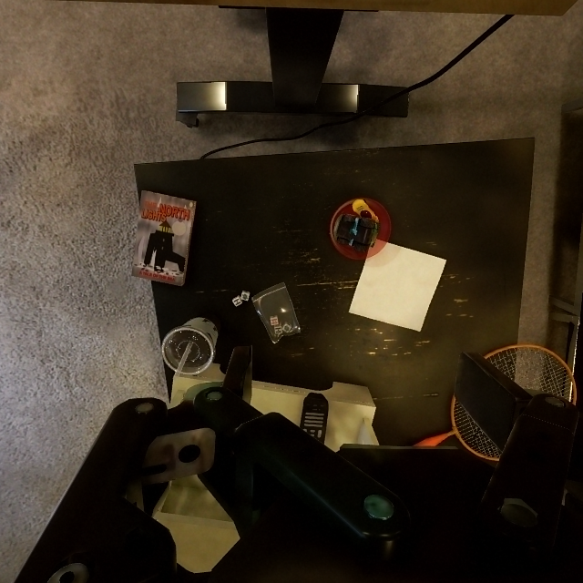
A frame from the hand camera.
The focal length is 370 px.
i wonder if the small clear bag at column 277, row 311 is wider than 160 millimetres Nope
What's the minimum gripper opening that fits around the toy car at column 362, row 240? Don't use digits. Fifty-six millimetres
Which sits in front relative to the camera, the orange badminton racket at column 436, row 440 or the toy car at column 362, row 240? The toy car
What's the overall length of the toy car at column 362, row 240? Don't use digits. Eighty-six millimetres
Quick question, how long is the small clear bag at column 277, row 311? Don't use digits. One hundred nine millimetres
